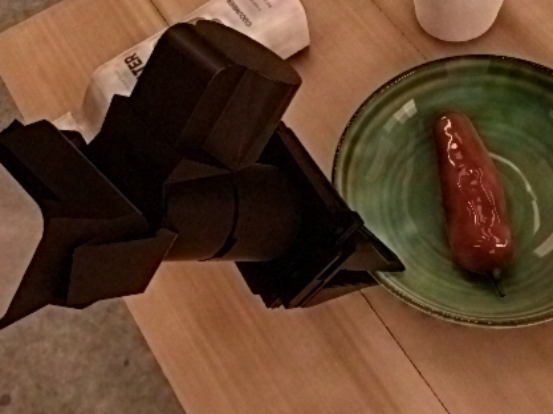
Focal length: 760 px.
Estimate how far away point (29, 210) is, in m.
0.274
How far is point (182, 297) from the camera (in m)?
0.546
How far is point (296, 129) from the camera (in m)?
0.598
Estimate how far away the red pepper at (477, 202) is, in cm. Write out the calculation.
Actual size: about 4.1 cm
Edge pixels: (443, 210), (503, 197)
Apparent size = sqrt((503 - 443)^2 + (210 - 197)^2) = 61 px
Distance from the camera = focal length * actual size / apparent size = 760 * 4.1 / 61 = 51.1 cm
